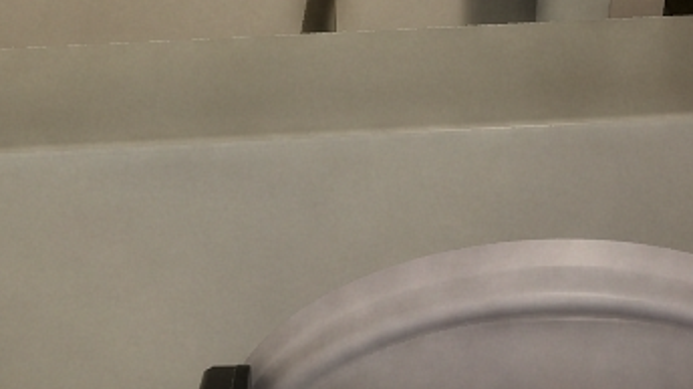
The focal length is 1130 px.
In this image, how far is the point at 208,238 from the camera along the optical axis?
21.9 centimetres

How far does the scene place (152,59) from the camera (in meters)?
0.231

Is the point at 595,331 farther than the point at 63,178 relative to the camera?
No

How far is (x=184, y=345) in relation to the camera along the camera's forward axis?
235mm

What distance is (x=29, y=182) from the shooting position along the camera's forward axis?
0.210 metres

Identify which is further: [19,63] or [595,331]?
[19,63]

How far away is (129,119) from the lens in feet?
0.697

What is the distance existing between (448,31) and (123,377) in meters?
0.100

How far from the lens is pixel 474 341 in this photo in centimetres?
13.6

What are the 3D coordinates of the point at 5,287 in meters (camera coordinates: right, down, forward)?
(-0.067, 0.018, 0.224)

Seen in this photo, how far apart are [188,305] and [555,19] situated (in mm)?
158

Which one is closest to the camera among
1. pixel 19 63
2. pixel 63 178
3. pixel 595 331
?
pixel 595 331

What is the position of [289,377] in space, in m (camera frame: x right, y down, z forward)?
(-0.007, 0.024, 0.146)

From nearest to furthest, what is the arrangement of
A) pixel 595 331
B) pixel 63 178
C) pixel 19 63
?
pixel 595 331
pixel 63 178
pixel 19 63

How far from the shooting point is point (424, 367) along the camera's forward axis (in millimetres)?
137

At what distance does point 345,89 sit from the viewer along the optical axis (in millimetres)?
218

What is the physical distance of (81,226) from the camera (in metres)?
0.216

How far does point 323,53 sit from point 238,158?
1.37 inches

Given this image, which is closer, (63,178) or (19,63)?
(63,178)

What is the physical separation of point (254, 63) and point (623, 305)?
0.114 metres

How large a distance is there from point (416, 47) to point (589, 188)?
46mm

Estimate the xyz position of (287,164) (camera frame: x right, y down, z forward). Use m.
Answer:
(-0.011, -0.006, 0.209)

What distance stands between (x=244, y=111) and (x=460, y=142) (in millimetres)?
41
